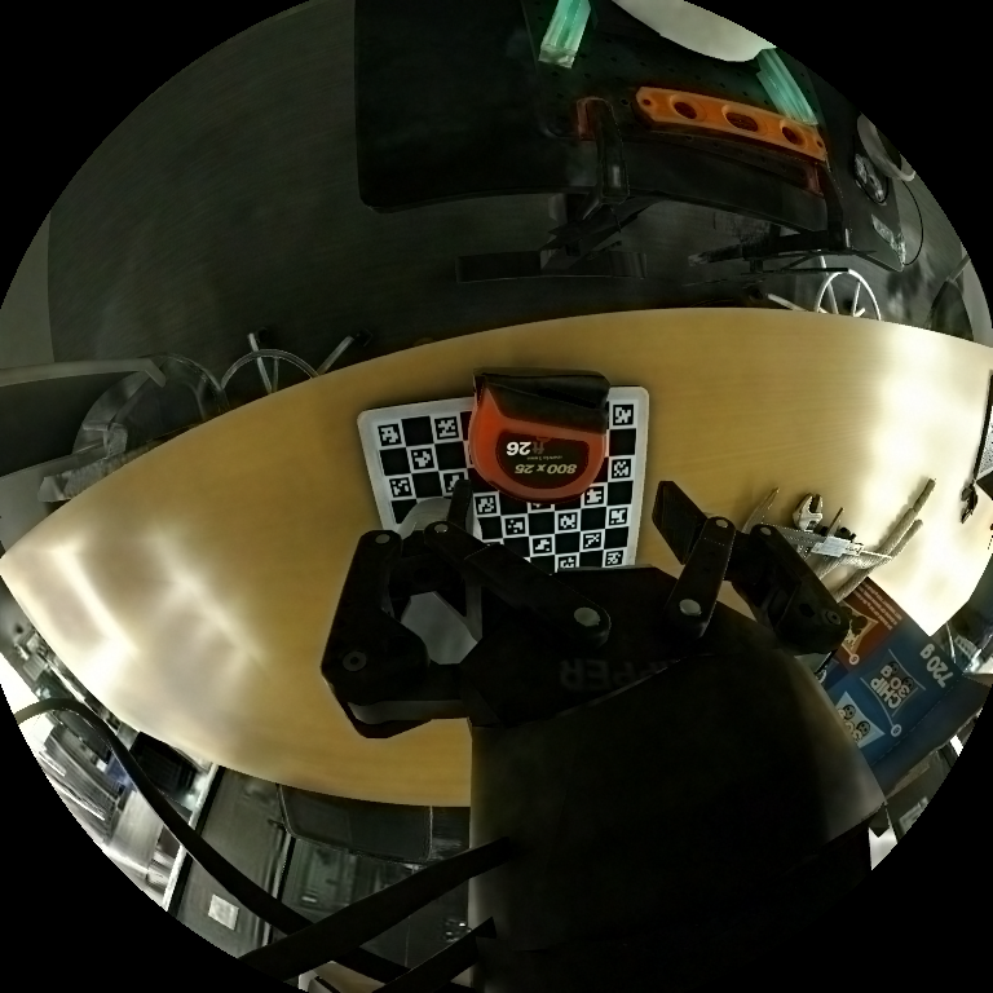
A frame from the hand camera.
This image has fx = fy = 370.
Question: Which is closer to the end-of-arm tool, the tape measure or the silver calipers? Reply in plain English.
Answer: It would be the tape measure.

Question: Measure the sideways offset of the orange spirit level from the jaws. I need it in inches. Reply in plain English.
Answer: Maybe 3.6 in to the right.

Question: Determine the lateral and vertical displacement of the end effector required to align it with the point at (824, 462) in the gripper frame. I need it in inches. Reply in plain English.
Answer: To line the gripper up with the point at (824, 462) in its own frame, it should move 11.4 in to the right and 0.6 in down.

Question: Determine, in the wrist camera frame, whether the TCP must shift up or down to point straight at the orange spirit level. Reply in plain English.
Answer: Up in the wrist-cam view.

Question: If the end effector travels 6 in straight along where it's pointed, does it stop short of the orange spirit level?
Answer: No.

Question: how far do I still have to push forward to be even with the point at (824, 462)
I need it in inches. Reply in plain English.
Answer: 3.3 in more.

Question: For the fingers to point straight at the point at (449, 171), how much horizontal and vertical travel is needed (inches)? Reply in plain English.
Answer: 2.6 in to the left and 7.7 in up should do it.

